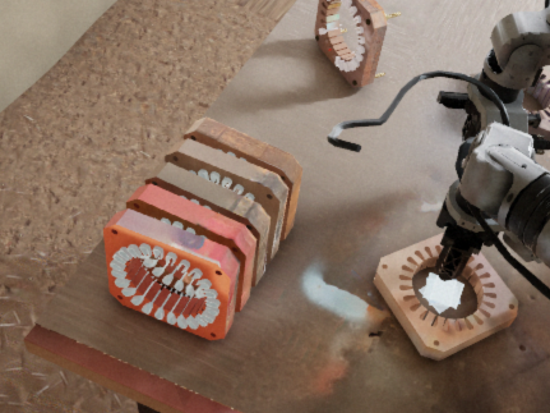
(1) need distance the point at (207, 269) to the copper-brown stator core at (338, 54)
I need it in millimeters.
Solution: 468 mm
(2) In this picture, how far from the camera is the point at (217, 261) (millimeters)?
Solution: 636 mm
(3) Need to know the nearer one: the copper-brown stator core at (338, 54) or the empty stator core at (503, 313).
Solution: The empty stator core
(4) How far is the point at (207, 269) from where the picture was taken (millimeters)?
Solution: 645 mm
